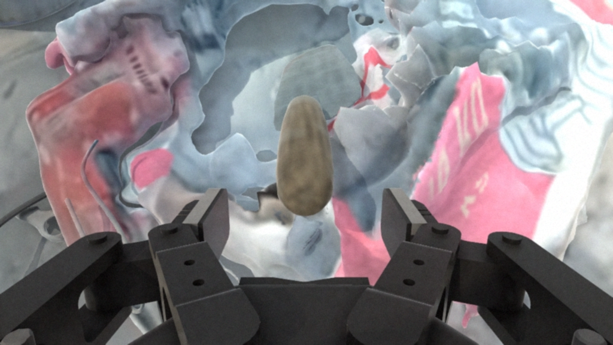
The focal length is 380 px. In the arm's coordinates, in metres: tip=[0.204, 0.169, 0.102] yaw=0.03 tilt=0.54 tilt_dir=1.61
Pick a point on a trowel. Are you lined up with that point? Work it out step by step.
Trowel: at (305, 169)
Spot straight below the gripper: (306, 236)
Error right in the image ≈ 0.000 m
Error up in the image ≈ 0.024 m
Image right, in the arm's axes = (cos(yaw), sin(yaw)) = (cos(0.03), sin(0.03)) = (1.000, 0.030)
Image up, in the arm's axes = (-sin(yaw), cos(yaw)) = (-0.030, 1.000)
Move = error right · image right + error up · image up = 0.000 · (1.000, 0.030) + 0.024 · (-0.030, 1.000) = (-0.001, 0.024) m
Target = tip + move = (0.204, 0.169) + (-0.001, 0.024) = (0.203, 0.193) m
Length of the move = √((-0.001)² + 0.024²) = 0.024 m
Lined up (within 0.02 m)? 0.024 ≥ 0.02, so no
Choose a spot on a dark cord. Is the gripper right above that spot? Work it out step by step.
Dark cord: at (2, 220)
Spot straight below the gripper: (306, 236)
Error right in the image ≈ -0.286 m
Error up in the image ≈ 0.020 m
Image right, in the arm's axes = (cos(yaw), sin(yaw)) = (cos(0.03), sin(0.03)) = (1.000, 0.030)
Image up, in the arm's axes = (-sin(yaw), cos(yaw)) = (-0.030, 1.000)
Move = error right · image right + error up · image up = -0.286 · (1.000, 0.030) + 0.020 · (-0.030, 1.000) = (-0.287, 0.011) m
Target = tip + move = (0.204, 0.169) + (-0.287, 0.011) = (-0.083, 0.180) m
Length of the move = √((-0.287)² + 0.011²) = 0.287 m
Lined up (within 0.02 m)? 0.287 ≥ 0.02, so no
